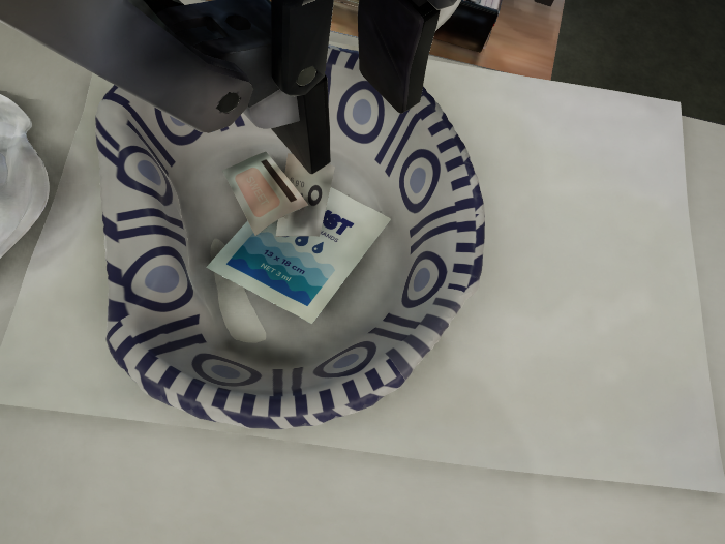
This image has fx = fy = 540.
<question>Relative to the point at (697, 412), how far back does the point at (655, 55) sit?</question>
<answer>47.8 in</answer>
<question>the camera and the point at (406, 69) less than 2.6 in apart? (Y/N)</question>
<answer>N</answer>
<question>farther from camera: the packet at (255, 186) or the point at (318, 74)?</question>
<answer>the packet at (255, 186)</answer>
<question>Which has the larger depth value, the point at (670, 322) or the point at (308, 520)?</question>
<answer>the point at (670, 322)</answer>
